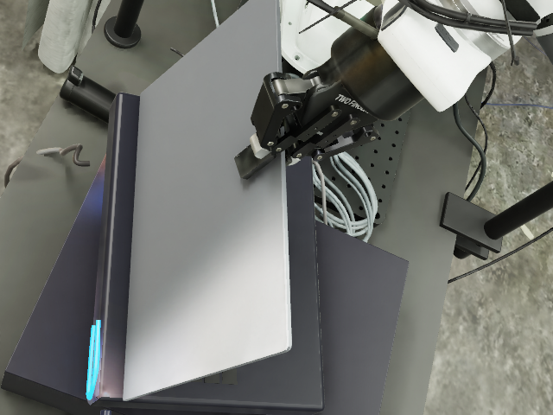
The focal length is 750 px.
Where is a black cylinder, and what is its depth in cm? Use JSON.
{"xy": [85, 98], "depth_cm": 94.4}
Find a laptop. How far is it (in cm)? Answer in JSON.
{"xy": [174, 204], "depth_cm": 71.5}
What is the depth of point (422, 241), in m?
1.092
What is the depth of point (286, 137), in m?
0.582
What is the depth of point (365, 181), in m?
1.046
